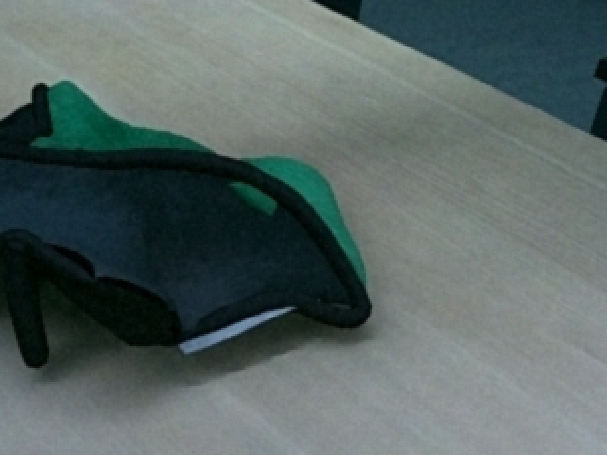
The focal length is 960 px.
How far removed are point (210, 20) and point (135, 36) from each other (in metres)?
0.066

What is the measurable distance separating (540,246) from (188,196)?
0.179m

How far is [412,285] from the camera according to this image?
39.6 cm

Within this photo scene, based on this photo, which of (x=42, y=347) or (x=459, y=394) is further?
(x=459, y=394)

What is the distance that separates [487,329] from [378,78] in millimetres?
260

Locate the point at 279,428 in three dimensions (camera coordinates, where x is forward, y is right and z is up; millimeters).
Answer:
(311, -7, -65)

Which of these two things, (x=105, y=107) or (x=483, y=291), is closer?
(x=483, y=291)

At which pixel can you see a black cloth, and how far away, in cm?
[74, 184], 34.6 cm

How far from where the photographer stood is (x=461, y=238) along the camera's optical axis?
438 mm

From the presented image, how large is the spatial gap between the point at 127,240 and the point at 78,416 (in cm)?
6.1

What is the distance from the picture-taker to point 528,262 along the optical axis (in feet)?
1.407

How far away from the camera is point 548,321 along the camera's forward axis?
389 millimetres

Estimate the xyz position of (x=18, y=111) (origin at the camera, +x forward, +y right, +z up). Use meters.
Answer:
(0.460, -0.132, 0.054)

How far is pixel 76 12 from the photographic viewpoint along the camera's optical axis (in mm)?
608

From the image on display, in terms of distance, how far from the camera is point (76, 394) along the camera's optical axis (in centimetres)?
31.1

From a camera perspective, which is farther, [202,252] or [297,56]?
[297,56]

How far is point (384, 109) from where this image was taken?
0.556 meters

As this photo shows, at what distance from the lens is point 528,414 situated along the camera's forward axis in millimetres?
335
